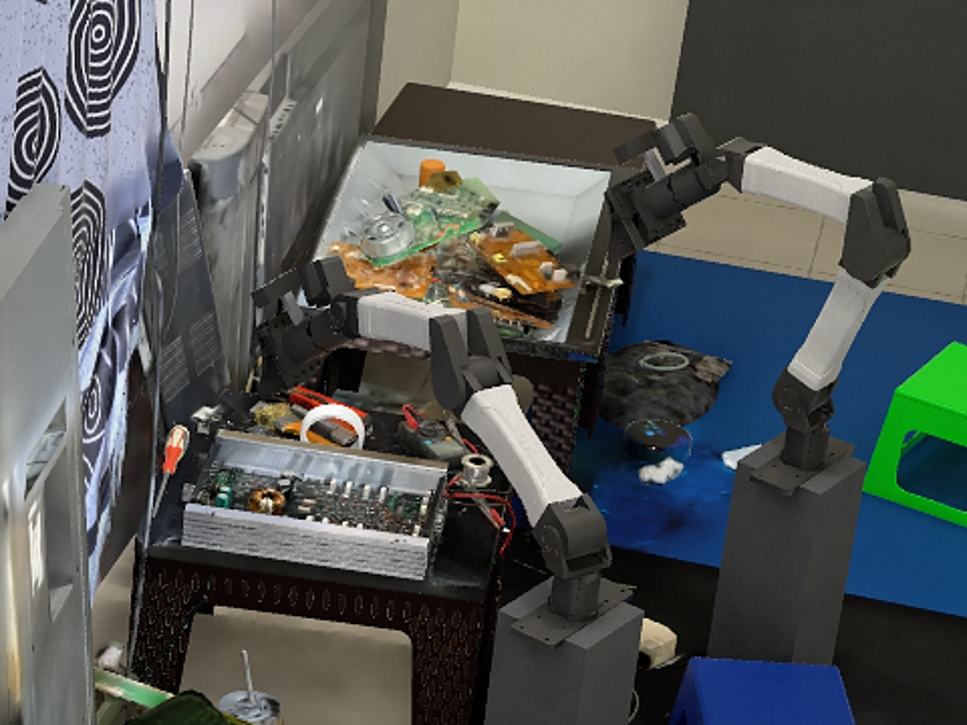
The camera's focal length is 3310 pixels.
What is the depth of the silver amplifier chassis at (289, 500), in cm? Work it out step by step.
Actual size ~ 35.2 cm
Endpoints: (185, 485), (442, 522)
Size in pixels = sqrt((442 - 185)**2 + (522 - 485)**2) = 260 px
Depth = focal length * actual size / size in pixels = 3310 * 35.2 / 260 = 448.1 cm
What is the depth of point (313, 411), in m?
4.621
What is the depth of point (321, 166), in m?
5.443
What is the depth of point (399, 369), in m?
5.834
